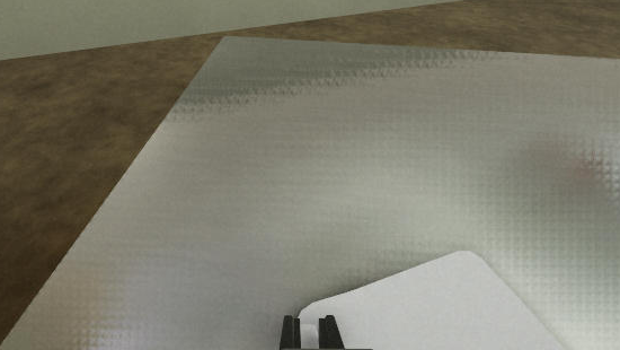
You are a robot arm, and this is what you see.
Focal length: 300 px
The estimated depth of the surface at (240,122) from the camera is 28.9 centimetres.
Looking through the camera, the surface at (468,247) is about 20.4 centimetres away.
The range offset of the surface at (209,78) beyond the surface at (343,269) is 16.1 centimetres.
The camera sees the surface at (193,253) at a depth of 19.0 centimetres.
